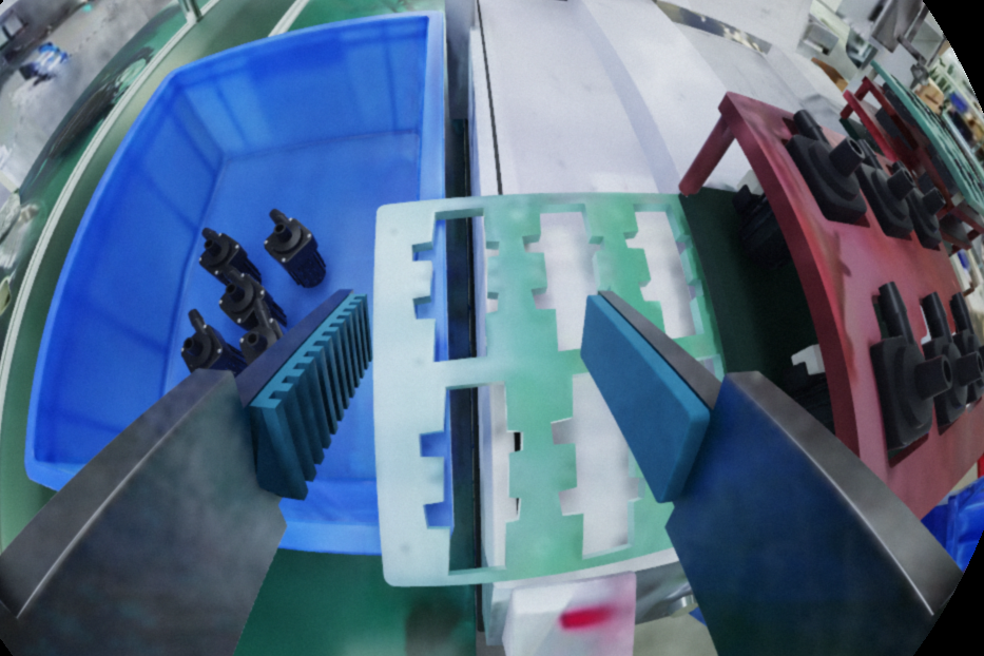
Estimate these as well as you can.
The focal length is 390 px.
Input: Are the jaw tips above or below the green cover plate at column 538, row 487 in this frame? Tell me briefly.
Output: The jaw tips appear above the green cover plate at column 538, row 487 in the frame.
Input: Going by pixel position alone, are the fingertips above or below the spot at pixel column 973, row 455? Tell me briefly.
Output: The fingertips appear above the spot at pixel column 973, row 455 in the frame.
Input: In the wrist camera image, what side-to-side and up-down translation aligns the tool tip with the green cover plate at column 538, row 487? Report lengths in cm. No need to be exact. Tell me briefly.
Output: Go 3 centimeters right and 9 centimeters down.
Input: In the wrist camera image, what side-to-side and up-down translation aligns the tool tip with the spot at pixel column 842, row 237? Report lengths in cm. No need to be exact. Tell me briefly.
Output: Go 15 centimeters right and 3 centimeters up.
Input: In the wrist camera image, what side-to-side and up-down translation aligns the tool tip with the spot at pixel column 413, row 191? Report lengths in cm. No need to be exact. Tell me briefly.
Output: Go 7 centimeters left and 2 centimeters up.
